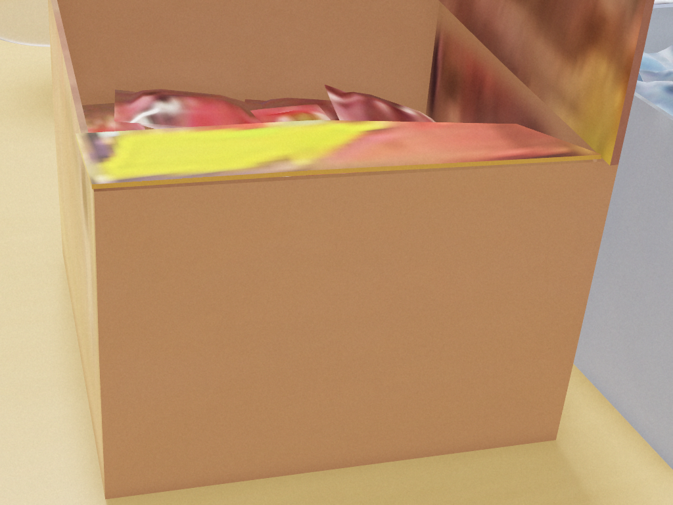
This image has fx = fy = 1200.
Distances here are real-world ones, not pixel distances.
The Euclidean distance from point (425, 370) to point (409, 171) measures 2.0 inches.
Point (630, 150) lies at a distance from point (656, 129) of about 0.4 inches.
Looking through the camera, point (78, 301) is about 11.3 inches away.
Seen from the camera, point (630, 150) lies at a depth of 11.0 inches.
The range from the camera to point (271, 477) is 10.6 inches.
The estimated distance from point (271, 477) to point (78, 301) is 2.5 inches.
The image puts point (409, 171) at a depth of 9.3 inches.
